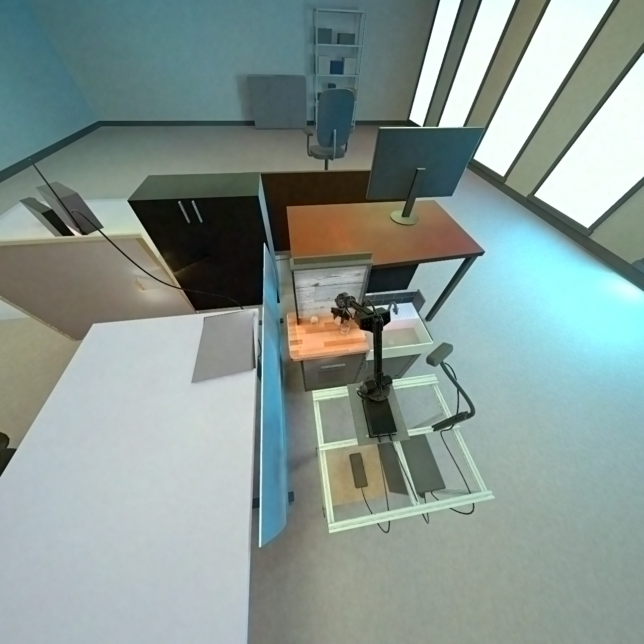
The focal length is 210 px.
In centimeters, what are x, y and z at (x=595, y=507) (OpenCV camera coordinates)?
(146.5, 99.6, 114.0)

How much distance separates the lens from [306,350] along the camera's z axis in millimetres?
1055

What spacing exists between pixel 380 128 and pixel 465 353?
5.304 feet

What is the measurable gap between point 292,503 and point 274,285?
1.214 meters

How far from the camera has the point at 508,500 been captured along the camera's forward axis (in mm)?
1148

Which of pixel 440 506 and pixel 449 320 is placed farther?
pixel 449 320

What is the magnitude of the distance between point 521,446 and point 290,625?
150.9 cm

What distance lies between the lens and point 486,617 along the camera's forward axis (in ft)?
2.999

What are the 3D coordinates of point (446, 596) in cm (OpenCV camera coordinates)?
(55.1, 122.1, 94.4)

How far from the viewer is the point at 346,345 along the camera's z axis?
107.8cm

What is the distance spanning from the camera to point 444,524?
1087mm

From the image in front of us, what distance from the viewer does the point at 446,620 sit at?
2.972 feet

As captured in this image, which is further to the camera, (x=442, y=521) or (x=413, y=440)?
(x=442, y=521)

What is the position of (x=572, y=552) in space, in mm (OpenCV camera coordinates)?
(1222, 1123, 1038)

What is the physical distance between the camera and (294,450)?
1262 mm

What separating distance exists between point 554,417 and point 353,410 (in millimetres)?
1562

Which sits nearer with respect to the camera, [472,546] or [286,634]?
[286,634]

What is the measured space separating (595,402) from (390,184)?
2.051 meters

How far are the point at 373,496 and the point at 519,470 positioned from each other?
0.926 meters

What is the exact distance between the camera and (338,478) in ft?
3.444

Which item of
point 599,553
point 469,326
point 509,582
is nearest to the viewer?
point 509,582

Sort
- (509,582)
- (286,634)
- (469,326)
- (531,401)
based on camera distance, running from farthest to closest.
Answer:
(469,326) > (531,401) > (509,582) > (286,634)

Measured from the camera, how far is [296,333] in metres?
1.115
